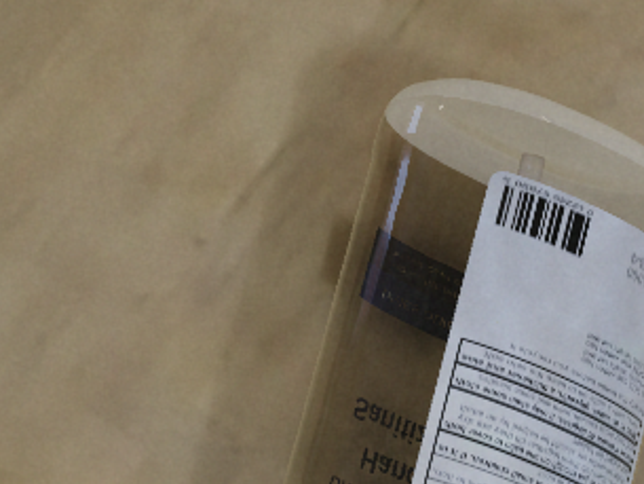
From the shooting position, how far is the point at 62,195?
3.177 feet

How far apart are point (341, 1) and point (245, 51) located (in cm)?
3.1

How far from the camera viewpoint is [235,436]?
3.113 feet

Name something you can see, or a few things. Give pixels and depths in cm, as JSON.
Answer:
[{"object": "clear pump bottle", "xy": [514, 254], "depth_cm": 88.0}]

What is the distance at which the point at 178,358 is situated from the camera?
95.5cm

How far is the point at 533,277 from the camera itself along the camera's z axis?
88.1 cm

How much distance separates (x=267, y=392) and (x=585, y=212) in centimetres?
11.5

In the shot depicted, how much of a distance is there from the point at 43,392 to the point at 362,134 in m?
0.117

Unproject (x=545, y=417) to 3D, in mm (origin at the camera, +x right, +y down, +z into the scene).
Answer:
(57, 45, 878)

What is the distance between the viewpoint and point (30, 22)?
983mm

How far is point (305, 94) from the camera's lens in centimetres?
97.6

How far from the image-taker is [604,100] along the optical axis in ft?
3.201

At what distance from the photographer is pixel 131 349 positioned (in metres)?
0.956

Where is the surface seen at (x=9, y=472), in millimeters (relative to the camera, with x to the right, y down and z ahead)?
(-86, 64, 946)

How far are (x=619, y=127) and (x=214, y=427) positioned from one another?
14.4cm
